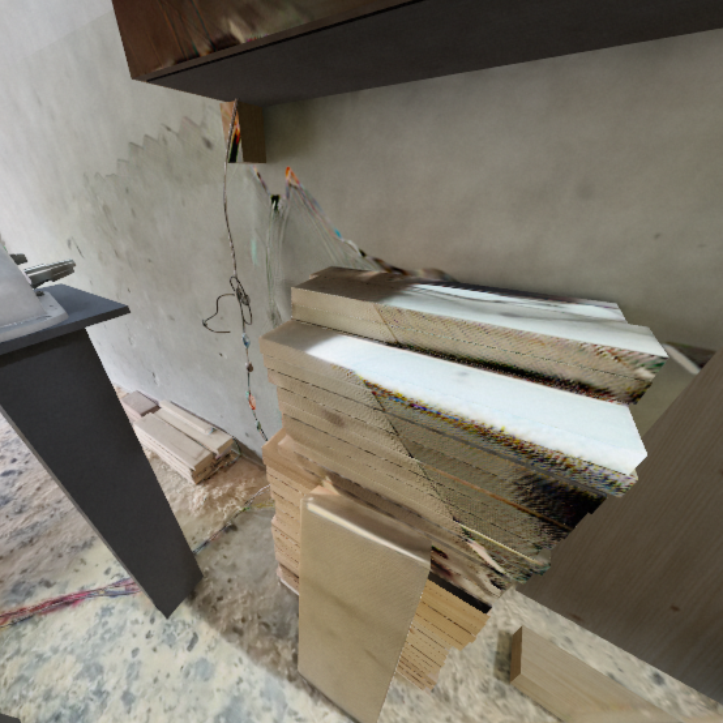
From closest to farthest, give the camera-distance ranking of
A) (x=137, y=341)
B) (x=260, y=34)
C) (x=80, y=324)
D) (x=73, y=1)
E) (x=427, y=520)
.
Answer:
(x=260, y=34) → (x=80, y=324) → (x=427, y=520) → (x=73, y=1) → (x=137, y=341)

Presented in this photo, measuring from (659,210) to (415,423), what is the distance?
400mm

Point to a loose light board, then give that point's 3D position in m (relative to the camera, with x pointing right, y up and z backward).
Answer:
[355, 617], at (-0.025, -0.494, -0.518)

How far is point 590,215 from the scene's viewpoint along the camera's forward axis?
1.599ft

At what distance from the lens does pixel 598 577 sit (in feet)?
2.928

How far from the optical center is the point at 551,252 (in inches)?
20.40

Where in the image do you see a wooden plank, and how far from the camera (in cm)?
(535, 407), 36.7 cm

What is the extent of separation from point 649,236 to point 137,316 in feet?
4.895

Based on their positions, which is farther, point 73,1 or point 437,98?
point 73,1

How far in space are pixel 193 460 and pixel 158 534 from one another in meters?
0.504

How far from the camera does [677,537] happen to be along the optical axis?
832mm

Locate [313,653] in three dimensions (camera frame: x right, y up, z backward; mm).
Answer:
(-126, -693, -613)

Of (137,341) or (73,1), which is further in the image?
(137,341)

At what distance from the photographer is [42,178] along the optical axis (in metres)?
0.987

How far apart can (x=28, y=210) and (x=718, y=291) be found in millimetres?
2229

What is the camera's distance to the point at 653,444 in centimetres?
82.9

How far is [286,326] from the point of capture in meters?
0.500

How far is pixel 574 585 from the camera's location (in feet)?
2.993

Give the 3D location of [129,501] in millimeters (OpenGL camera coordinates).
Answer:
(-507, -308, -509)
